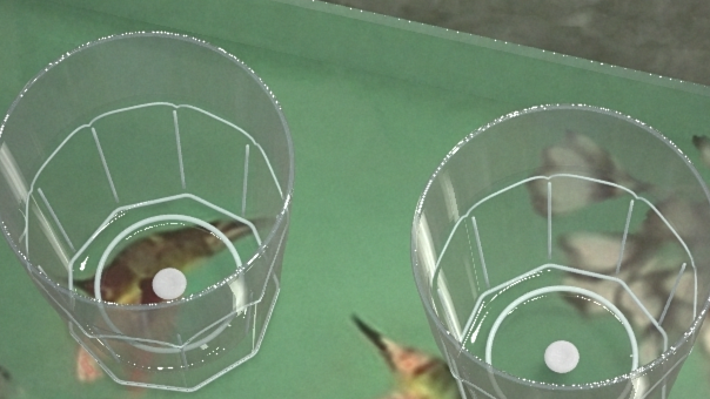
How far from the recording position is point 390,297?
93.9cm

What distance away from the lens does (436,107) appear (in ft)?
3.162

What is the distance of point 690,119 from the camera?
0.950 metres

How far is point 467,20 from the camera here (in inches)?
38.61

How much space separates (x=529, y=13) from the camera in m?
0.981

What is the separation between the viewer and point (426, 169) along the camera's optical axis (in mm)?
956

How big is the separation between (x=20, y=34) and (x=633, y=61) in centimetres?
18.8

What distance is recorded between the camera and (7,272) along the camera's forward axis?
947mm

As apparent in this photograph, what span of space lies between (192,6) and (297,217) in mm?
75

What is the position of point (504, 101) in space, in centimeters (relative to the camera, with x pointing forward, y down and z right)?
(96.1, -3.0, 4.5)

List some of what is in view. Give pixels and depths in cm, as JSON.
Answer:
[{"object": "clear glass", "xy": [160, 295], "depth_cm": 93.3}]

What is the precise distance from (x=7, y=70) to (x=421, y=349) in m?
0.156

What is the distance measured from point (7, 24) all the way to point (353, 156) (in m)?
0.116

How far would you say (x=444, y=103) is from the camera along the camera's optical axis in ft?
3.163

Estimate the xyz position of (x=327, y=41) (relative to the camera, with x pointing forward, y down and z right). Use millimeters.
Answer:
(966, -48, -8)
